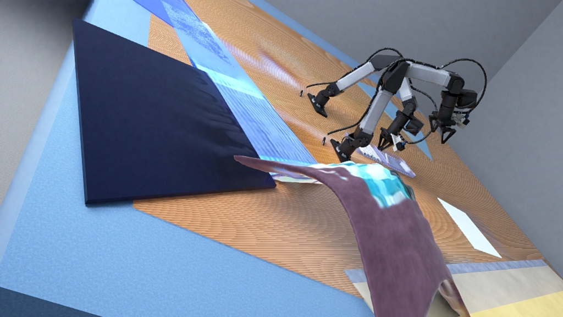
Input: Estimate the distance from the camera to point 464,176.
Output: 347 centimeters
Input: Given the white sheet at 469,231 and point 319,179, return the one closer to the camera.
Output: Point 319,179
Input: Depth reading at the dark rectangular panel at 160,116?
Output: 147 centimeters
Input: Ranking point 437,222 and point 213,240 by distance from the camera, which comes out farther?
Output: Point 437,222
Input: In this picture, how far from the camera is point 445,227?
Output: 233 centimeters
